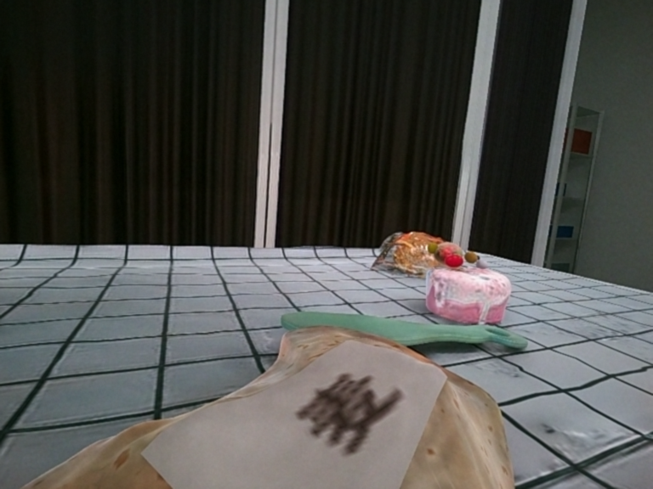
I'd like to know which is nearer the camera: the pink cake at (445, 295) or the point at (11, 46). the pink cake at (445, 295)
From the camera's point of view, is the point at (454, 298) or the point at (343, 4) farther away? the point at (343, 4)
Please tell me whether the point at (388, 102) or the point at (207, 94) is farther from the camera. the point at (388, 102)
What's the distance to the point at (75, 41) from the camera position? 23.3 inches
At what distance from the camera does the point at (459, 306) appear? 10.5 inches
